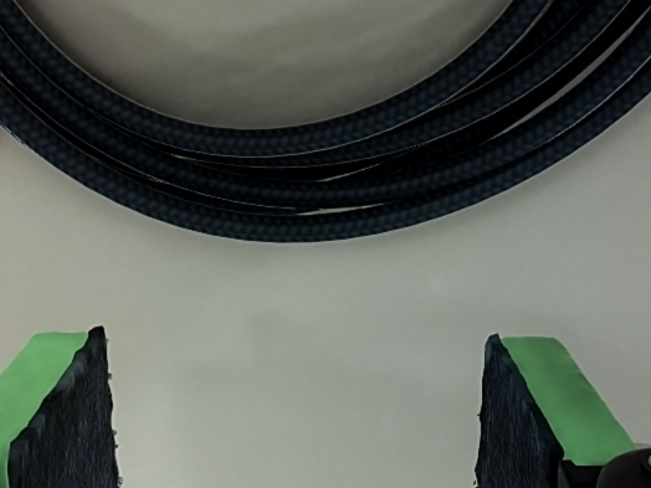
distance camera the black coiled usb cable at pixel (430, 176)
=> 16.7 cm
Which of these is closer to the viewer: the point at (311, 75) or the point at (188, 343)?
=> The point at (311, 75)
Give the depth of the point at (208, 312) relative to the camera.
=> 20.6 cm
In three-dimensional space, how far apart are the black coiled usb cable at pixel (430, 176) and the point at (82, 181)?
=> 5.5 cm
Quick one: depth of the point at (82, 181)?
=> 16.6 cm
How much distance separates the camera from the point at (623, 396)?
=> 21.7 cm
